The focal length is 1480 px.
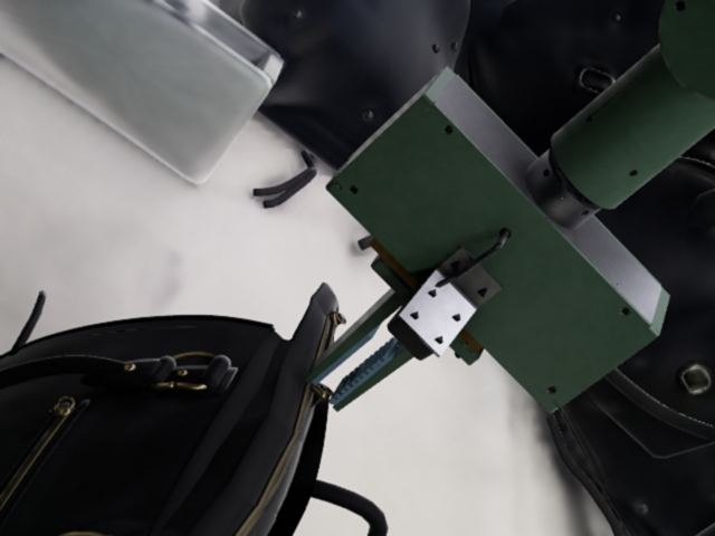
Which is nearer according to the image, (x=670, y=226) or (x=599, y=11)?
(x=670, y=226)

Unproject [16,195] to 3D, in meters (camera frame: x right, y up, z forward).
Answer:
(-0.232, 0.049, 1.009)

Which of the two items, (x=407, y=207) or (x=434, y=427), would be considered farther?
(x=434, y=427)

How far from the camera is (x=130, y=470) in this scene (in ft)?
2.218

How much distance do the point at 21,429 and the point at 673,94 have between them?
35.4cm

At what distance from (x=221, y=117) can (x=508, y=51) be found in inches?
18.31

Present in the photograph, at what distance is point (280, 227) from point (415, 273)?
1.687 feet

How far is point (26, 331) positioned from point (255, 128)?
0.448m

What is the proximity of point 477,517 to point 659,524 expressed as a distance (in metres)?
0.191

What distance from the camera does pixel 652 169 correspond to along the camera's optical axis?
65.0 centimetres

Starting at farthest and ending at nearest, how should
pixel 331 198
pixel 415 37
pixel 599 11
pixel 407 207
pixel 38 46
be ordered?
1. pixel 599 11
2. pixel 415 37
3. pixel 331 198
4. pixel 38 46
5. pixel 407 207

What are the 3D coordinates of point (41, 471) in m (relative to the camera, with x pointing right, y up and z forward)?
(-0.147, -0.095, 0.691)

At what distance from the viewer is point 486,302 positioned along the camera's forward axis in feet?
2.281

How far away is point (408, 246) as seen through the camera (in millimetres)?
695

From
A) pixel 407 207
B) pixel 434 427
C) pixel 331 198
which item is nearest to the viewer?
pixel 407 207

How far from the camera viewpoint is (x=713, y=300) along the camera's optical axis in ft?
4.084

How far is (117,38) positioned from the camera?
1.088 meters

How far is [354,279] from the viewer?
1.234 m

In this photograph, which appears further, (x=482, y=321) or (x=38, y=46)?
(x=38, y=46)

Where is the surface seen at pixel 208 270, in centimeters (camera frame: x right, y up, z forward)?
(-11.1, -0.2, 110.5)

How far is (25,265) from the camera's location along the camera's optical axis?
0.974 m

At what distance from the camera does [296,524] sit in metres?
0.704

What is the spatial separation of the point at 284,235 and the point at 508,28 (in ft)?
1.467
